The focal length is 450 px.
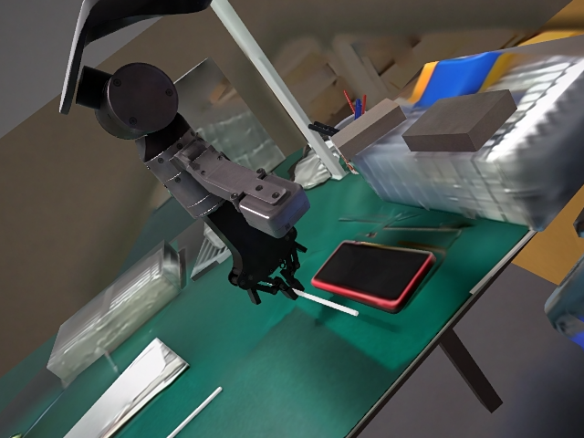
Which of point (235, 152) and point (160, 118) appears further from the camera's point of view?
point (235, 152)

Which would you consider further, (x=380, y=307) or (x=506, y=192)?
(x=380, y=307)

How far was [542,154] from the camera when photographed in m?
0.41

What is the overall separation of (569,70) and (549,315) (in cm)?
26.6

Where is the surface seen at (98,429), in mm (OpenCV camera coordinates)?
(-273, 297, 642)

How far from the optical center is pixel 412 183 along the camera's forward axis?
1.785 ft

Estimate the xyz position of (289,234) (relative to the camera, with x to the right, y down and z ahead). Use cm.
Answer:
(-0.2, 1.7, 49.8)

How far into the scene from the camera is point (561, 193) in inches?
16.60

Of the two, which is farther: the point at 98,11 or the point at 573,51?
the point at 573,51

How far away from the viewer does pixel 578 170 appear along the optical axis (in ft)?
1.40

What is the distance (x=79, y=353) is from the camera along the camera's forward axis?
84.3 centimetres

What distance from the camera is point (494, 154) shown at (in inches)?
15.96

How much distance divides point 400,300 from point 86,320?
703 millimetres

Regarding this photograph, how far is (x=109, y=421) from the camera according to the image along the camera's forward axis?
2.102ft

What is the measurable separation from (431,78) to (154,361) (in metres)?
0.60

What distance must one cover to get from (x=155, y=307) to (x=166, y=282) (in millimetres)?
53

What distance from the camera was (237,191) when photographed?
36.3cm
